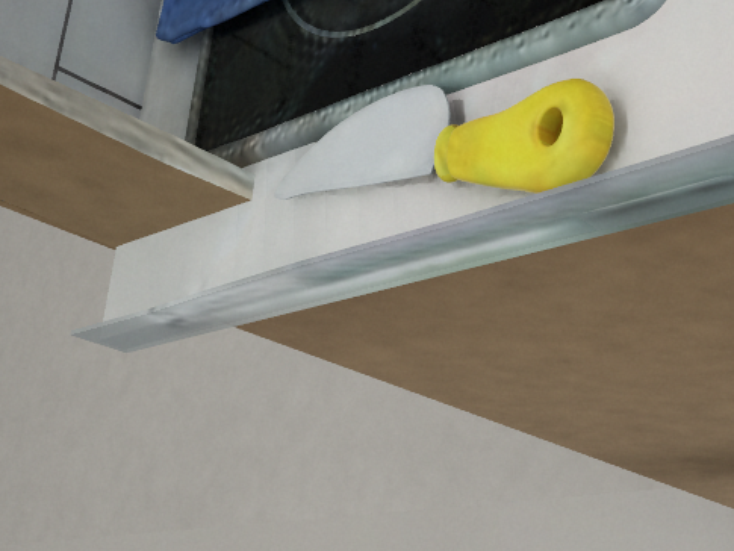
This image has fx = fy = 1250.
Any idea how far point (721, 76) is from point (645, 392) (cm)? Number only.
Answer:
25.2
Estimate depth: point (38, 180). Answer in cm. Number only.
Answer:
40.5
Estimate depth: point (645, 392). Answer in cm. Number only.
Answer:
51.5
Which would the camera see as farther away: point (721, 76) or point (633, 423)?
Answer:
point (633, 423)
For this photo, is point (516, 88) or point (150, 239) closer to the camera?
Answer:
point (516, 88)
